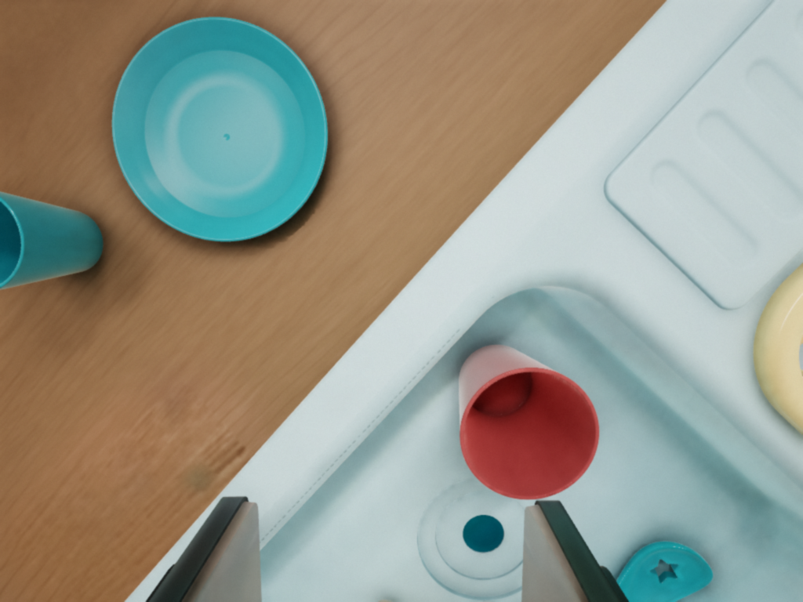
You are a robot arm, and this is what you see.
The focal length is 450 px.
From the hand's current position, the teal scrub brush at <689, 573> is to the right.
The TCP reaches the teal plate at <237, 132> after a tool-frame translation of 7.5 centimeters to the left, 12.5 centimeters up and 12.4 centimeters forward.
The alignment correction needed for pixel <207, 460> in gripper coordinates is 10.1 centimeters to the left and 4.2 centimeters down.
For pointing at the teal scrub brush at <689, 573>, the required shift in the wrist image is down.
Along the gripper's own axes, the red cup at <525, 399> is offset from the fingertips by 5.4 centimeters to the right, 0.8 centimeters up and 8.4 centimeters forward.
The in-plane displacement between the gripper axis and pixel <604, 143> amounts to 5.5 centimeters to the right and 9.6 centimeters up.
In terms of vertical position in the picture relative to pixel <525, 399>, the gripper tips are further down.
